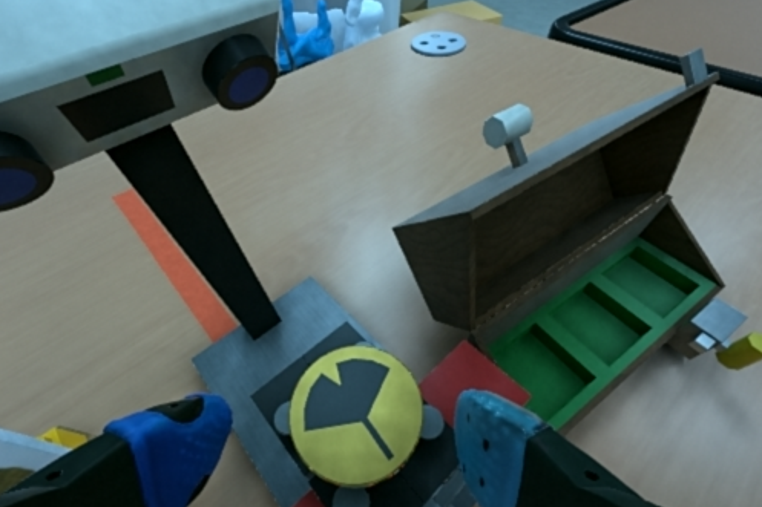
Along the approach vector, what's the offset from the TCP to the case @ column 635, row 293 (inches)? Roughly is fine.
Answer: approx. 5 inches
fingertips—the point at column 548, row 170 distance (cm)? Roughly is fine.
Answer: approx. 12 centimetres
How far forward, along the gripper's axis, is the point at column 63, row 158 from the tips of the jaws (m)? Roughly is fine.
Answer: approx. 0.02 metres
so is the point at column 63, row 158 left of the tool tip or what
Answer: yes
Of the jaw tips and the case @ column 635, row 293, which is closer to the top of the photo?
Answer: the case @ column 635, row 293
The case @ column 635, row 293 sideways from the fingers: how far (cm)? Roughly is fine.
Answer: 19 centimetres to the right
